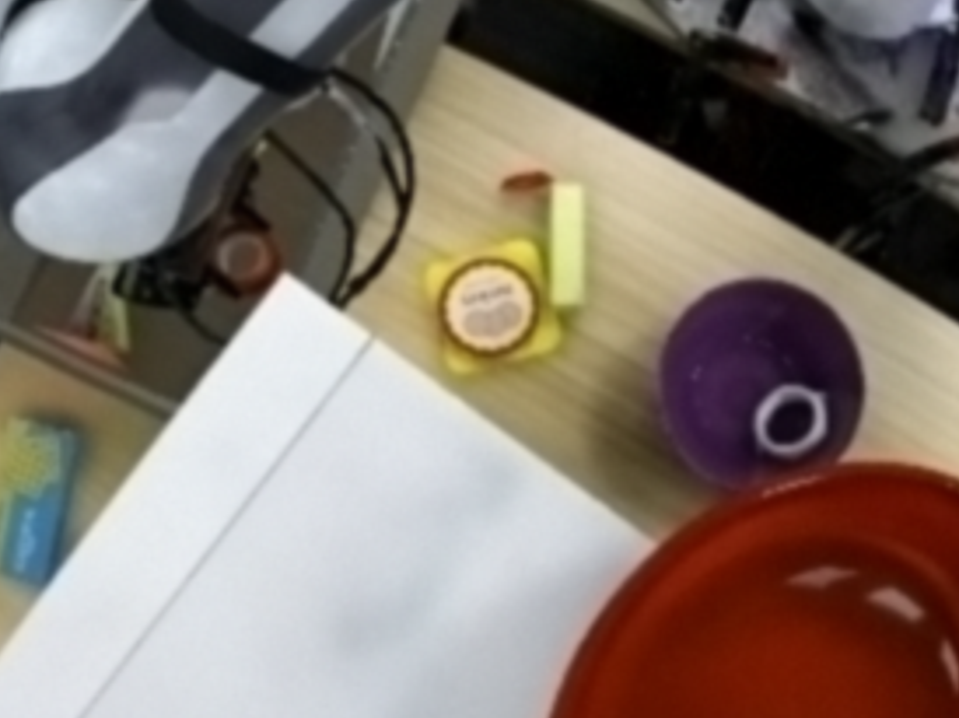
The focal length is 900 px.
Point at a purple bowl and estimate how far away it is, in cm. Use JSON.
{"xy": [778, 337], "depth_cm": 64.9}
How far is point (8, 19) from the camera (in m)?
0.334
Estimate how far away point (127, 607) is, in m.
0.275
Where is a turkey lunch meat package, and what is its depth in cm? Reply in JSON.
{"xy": [512, 281], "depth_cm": 69.2}
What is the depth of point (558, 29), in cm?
170.2
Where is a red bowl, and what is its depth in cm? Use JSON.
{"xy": [834, 663], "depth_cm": 23.5}
